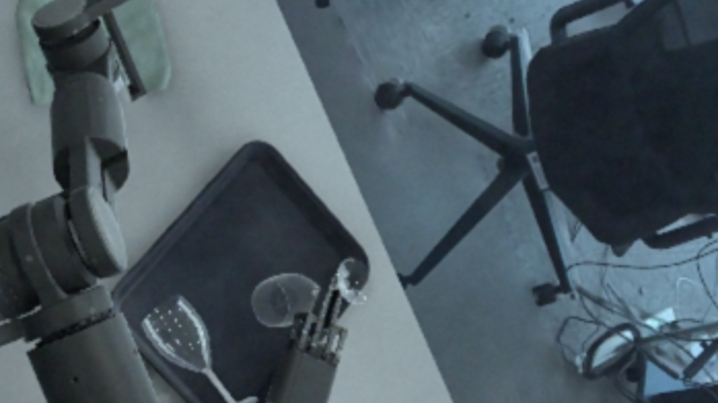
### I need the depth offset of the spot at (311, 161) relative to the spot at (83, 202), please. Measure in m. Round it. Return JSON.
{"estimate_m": 1.0}

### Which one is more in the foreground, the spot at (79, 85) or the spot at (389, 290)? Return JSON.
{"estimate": "spot at (79, 85)"}

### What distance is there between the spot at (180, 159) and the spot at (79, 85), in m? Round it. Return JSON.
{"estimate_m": 0.6}

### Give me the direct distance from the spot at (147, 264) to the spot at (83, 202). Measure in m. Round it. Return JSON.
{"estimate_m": 0.7}

